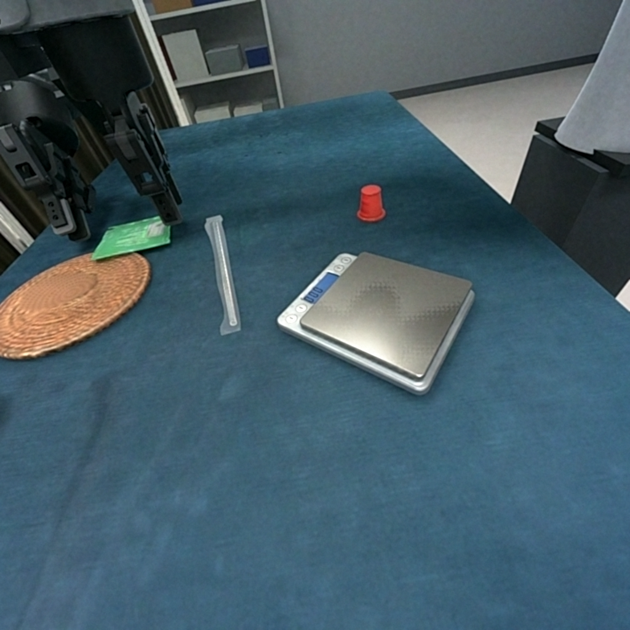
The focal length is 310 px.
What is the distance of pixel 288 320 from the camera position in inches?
9.72

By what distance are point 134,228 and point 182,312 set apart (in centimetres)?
19.5

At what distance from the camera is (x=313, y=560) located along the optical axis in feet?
0.487

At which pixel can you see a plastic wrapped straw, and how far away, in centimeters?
(227, 298), 28.1 centimeters

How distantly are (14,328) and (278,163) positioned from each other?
1.326 ft

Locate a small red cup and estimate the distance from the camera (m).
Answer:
(370, 200), 0.336 m

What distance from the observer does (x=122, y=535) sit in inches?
6.57

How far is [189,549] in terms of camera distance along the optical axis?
15.8 cm

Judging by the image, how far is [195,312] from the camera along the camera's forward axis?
0.930 feet

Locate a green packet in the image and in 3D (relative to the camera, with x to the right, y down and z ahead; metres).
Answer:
(119, 242), at (-0.234, -0.087, 0.373)

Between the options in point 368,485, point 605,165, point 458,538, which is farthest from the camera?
point 605,165

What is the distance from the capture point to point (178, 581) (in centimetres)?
15.0

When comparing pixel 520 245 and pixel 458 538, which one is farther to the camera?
pixel 520 245

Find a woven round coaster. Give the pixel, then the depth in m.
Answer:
(26, 327), 0.291 m

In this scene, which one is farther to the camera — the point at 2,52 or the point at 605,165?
the point at 605,165

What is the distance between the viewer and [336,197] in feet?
1.314

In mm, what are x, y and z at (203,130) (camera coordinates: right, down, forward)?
(-255, -425, 717)

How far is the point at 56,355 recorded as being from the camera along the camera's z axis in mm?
269

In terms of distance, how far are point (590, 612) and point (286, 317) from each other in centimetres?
21.8

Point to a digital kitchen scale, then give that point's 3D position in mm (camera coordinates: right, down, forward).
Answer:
(374, 332), at (41, 12, 216)

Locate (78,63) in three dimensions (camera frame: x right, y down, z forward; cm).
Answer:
(-18.9, -20.1, 24.9)

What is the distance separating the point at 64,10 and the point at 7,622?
0.374 meters
